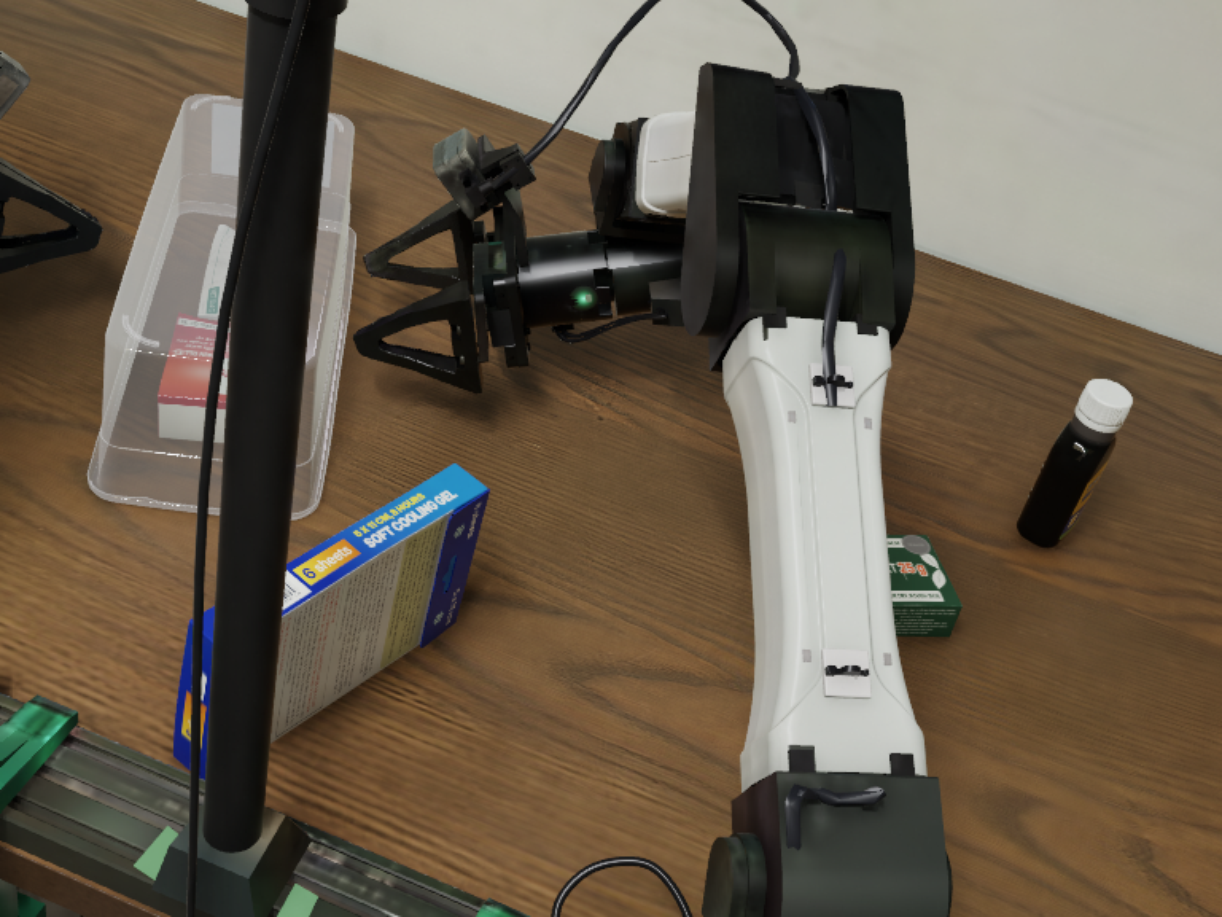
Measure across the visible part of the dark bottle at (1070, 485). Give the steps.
True size ≈ 3.6 cm
Opposite edges: (1040, 470), (1089, 495)
Size in the image = √((1089 − 1040)² + (495 − 470)²) = 55 px
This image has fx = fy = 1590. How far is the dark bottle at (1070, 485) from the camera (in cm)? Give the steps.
Depth = focal length × true size ÷ size in the image = 1590 × 3.6 ÷ 55 = 104.1 cm
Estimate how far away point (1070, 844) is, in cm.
83.2
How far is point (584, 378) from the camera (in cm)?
106.8
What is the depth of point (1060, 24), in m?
1.154
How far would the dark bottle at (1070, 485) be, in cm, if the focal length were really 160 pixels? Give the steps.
Depth = focal length × true size ÷ size in the image = 160 × 3.6 ÷ 55 = 10.5 cm
